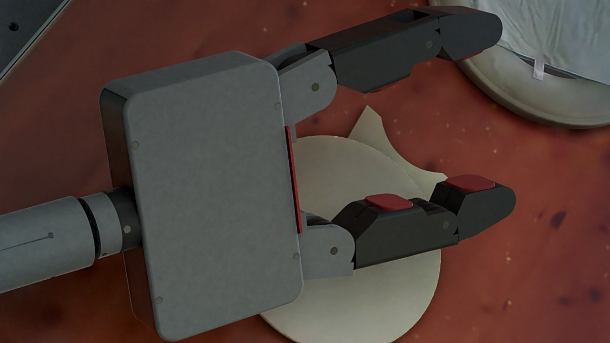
[request] Depth ordering question: the surface at (16, 286) in front of the surface at (307, 282) relative to the camera? (Y/N)
[reply] Y
[request] What's the distance to the surface at (299, 44) from the camera position (m)? Number only.
[reply] 1.118
[request] how far away is the surface at (160, 227) from the camera in this shot
In m, please. Number only.
[reply] 1.057
[request] Tell me the distance from the viewpoint to the surface at (295, 300). In m, please. Number only.
[reply] 1.205
[request] dist the surface at (45, 240) to the surface at (307, 282) (m)? Number only.
[reply] 0.259
[request] Find the distance between the surface at (299, 44) and the surface at (228, 211). In m, please. Number only.
[reply] 0.131
[request] Determine the distance from the surface at (16, 286) to the surface at (160, 227). In m, please. Number only.
[reply] 0.102
